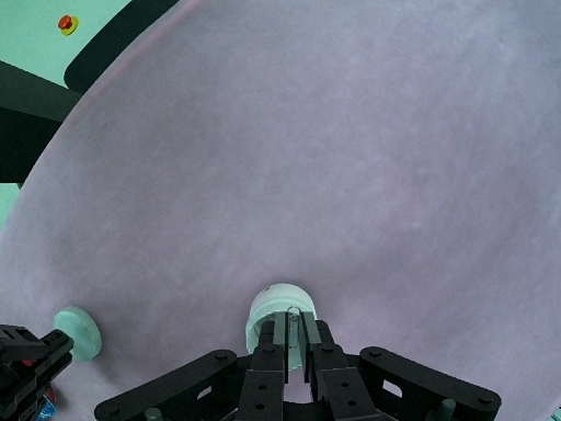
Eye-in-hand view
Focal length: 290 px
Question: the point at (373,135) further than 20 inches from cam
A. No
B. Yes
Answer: A. No

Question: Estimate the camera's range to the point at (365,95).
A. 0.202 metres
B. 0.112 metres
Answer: A. 0.202 metres

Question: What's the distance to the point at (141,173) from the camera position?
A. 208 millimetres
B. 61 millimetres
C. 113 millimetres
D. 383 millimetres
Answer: A. 208 millimetres

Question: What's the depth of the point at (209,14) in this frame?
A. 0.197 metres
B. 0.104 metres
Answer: A. 0.197 metres

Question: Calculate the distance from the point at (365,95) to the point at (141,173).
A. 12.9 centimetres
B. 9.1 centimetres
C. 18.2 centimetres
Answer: C. 18.2 centimetres

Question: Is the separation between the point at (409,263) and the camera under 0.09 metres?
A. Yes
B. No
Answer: B. No

